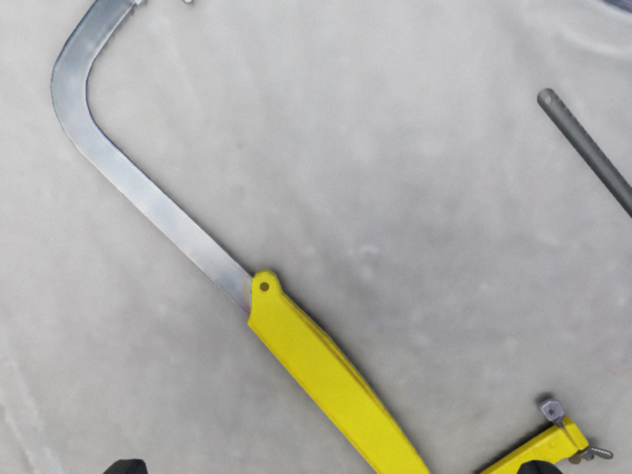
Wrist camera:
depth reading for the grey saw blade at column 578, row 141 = 11.1 inches
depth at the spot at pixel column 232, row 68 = 10.5 inches
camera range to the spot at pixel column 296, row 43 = 10.5 inches
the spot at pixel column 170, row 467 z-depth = 12.2 inches
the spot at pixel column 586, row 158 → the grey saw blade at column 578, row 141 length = 0.4 inches
